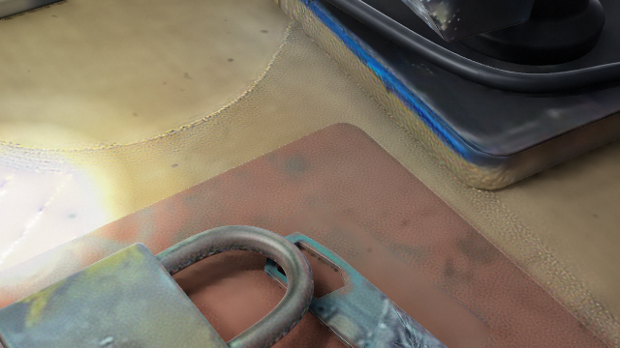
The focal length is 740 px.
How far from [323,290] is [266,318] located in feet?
0.088

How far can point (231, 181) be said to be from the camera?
0.744 ft

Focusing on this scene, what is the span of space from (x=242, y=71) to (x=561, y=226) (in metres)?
0.125

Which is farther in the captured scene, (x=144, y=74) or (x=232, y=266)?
(x=144, y=74)

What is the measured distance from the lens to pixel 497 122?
0.232 metres

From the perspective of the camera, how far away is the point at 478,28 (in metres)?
0.215

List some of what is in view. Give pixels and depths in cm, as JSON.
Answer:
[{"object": "black hose", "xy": [431, 54], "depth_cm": 25.0}]

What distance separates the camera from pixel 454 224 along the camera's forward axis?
218 millimetres

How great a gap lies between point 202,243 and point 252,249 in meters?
0.013

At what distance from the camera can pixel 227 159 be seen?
0.239 m

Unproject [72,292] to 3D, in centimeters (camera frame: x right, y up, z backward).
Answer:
(-5.5, -2.7, -17.1)

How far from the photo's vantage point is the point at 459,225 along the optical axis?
0.218 meters

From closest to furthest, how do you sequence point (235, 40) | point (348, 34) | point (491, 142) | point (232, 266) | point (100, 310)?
point (100, 310), point (232, 266), point (491, 142), point (348, 34), point (235, 40)

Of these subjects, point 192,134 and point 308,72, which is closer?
point 192,134

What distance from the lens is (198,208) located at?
218 millimetres

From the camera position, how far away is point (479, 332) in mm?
191

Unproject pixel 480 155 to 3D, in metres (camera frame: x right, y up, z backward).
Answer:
(0.052, 0.006, -0.224)

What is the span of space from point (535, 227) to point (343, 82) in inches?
3.51
